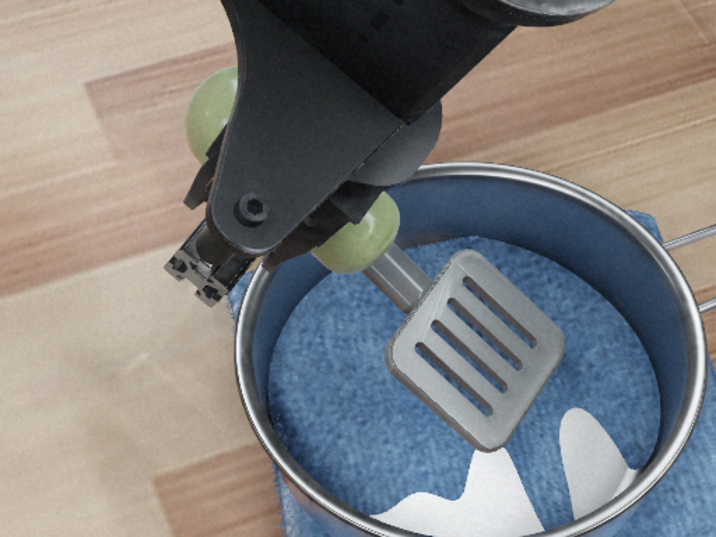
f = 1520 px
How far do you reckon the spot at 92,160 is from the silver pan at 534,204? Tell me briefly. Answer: About 0.12 metres, straight-line.
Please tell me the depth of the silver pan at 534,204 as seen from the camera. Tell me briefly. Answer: It's roughly 0.36 metres from the lens.
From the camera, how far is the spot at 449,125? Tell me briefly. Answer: Somewhere near 0.41 metres.
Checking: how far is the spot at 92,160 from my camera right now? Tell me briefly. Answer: Close to 0.40 metres.
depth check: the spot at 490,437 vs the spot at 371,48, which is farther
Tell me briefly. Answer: The more distant is the spot at 490,437.
